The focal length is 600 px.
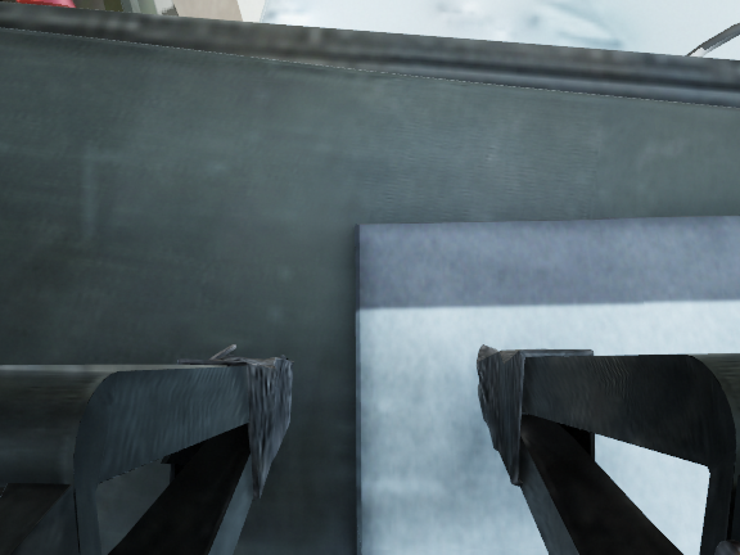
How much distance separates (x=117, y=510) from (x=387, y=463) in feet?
0.20

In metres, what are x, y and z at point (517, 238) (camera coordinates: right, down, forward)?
(0.038, -0.010, 0.154)

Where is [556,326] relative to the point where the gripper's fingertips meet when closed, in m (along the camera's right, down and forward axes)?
(0.043, -0.007, 0.017)

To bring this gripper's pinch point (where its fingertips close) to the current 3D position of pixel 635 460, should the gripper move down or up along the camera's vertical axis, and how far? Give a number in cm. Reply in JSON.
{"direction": "down", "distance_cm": 2.2}

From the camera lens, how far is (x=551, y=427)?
10.5 centimetres

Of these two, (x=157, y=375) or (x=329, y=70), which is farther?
(x=329, y=70)

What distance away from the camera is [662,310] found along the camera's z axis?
147 mm

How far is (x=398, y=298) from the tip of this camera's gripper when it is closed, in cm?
2.5

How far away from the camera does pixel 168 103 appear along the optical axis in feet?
0.58

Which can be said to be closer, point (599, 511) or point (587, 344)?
point (599, 511)

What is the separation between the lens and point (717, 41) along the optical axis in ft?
0.64

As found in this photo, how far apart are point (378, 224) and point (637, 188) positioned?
72 mm

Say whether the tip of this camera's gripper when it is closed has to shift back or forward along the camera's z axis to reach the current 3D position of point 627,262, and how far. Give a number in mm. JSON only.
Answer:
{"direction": "forward", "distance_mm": 22}

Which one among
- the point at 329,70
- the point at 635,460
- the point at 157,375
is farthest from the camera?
the point at 329,70

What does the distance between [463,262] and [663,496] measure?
0.227ft

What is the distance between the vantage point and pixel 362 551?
0.13 meters

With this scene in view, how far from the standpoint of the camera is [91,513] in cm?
5.3

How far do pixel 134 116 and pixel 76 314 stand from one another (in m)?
0.06

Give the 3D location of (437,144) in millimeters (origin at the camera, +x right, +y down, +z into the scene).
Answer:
(19, -38, 170)

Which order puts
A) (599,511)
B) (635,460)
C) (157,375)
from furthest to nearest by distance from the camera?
1. (635,460)
2. (599,511)
3. (157,375)

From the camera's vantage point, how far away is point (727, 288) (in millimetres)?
148

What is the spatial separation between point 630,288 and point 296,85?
0.11 metres

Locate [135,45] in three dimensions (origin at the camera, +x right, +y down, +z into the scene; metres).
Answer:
(-0.071, -0.071, 0.184)

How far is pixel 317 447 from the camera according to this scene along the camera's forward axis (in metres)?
0.14

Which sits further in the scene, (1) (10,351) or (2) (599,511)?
(1) (10,351)

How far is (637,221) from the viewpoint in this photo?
0.15m

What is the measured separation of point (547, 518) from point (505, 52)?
140 millimetres
